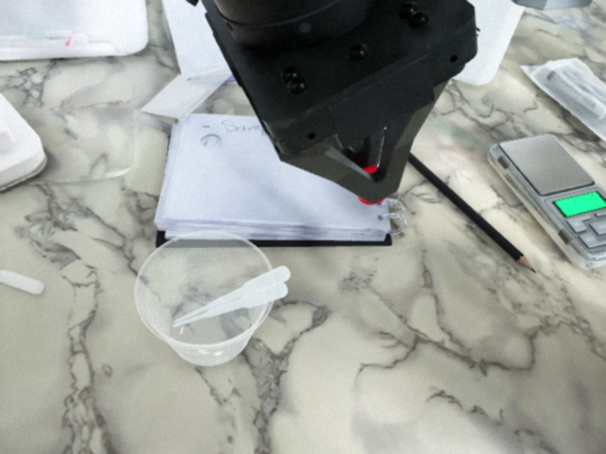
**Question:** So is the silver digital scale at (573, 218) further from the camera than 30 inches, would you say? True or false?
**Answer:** false

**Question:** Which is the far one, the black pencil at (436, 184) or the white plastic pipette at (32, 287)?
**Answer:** the black pencil

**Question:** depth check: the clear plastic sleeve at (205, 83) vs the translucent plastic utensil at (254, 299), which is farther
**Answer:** the clear plastic sleeve

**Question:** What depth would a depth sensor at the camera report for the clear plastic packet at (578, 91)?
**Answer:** 17.8 inches

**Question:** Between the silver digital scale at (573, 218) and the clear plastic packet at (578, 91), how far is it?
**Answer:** 6.3 inches

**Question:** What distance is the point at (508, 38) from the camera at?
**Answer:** 17.1 inches

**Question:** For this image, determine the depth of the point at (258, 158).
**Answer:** 14.3 inches

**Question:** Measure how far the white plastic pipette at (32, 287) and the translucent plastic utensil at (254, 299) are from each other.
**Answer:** 5.5 inches

